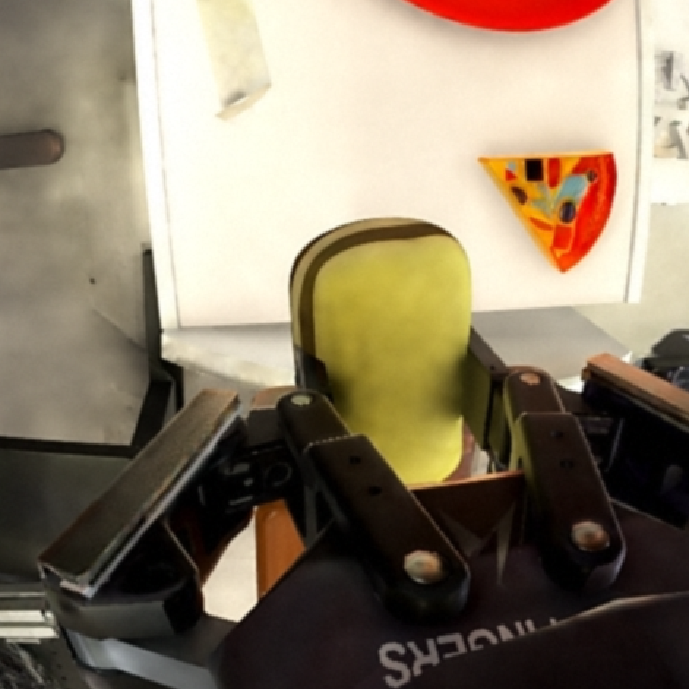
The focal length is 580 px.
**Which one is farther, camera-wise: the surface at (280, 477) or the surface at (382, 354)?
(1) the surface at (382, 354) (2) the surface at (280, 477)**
1

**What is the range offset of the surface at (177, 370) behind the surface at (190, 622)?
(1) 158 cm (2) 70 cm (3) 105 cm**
3

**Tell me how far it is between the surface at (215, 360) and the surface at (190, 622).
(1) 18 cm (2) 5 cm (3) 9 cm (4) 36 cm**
1

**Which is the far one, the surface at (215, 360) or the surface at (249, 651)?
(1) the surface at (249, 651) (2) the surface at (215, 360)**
2

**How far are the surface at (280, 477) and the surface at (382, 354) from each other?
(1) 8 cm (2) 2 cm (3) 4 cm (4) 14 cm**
3

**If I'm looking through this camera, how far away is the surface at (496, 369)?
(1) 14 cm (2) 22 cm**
1

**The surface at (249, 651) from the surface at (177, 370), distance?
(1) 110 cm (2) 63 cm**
1

